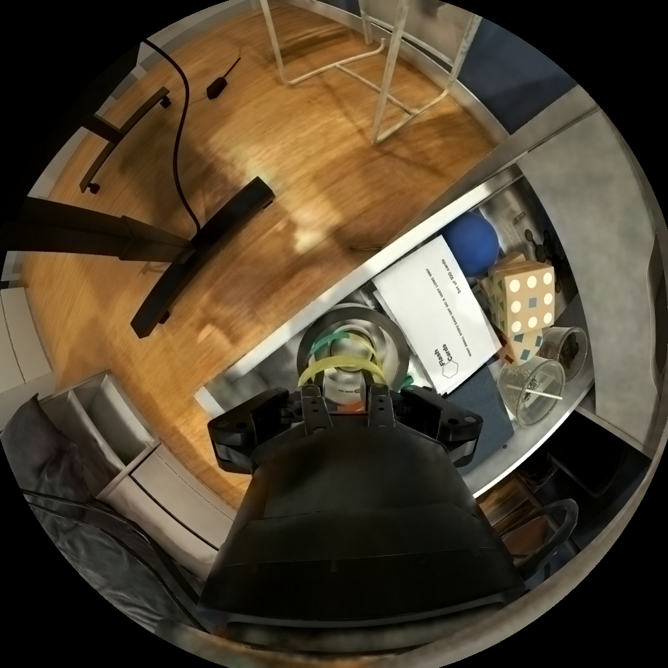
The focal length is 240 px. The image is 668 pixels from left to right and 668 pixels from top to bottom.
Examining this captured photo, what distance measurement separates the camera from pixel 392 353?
0.733 feet

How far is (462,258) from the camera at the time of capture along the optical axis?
0.183 metres

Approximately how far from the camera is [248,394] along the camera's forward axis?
213mm

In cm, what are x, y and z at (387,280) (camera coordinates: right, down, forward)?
(4.5, -4.4, 19.5)

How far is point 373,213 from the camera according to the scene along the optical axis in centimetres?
69.0

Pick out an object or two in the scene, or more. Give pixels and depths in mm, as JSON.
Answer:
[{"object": "yellow wristband", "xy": [331, 361], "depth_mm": 168}, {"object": "puzzle cube", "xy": [528, 283], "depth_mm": 150}]

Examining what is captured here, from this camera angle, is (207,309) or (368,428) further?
(207,309)

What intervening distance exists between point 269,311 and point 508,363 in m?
0.668

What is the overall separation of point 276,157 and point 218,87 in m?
0.534

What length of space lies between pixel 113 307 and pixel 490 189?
1.241m

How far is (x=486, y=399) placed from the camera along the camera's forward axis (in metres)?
0.234

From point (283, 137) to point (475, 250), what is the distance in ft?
2.710

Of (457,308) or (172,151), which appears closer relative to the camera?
(457,308)

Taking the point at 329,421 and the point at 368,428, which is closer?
the point at 368,428

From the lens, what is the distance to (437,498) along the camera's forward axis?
37mm

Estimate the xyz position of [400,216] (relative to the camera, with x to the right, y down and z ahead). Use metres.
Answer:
(0.212, -0.375, 0.691)

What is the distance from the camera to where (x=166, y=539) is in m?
0.504

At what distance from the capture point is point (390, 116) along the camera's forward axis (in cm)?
61.6
